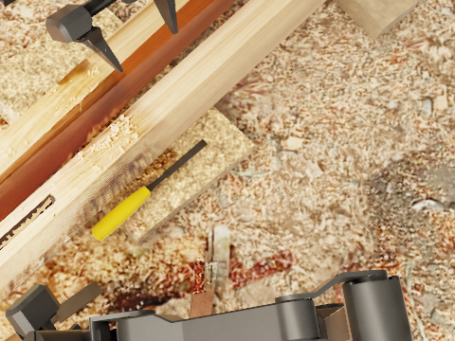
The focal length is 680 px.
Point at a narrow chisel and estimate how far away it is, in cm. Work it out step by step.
Position in the image: (100, 231)
Edge pixels: (94, 236), (203, 139)
Apparent size = sqrt((203 - 94)^2 + (236 - 139)^2) = 146 px
Actual size ≈ 23.5 cm
Depth = focal length * actual size / apparent size = 680 * 23.5 / 146 = 109.5 cm
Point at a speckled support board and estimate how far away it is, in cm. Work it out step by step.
Position in the image: (169, 201)
Edge pixels: (122, 231), (235, 126)
Apparent size = sqrt((235 - 122)^2 + (231 - 126)^2) = 154 px
Actual size ≈ 25.1 cm
Depth = focal length * actual size / apparent size = 680 * 25.1 / 154 = 110.8 cm
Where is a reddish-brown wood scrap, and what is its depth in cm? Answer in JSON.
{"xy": [205, 291], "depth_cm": 104.4}
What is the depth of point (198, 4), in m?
1.014
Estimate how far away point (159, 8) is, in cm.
86.5
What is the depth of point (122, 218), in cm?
101.2
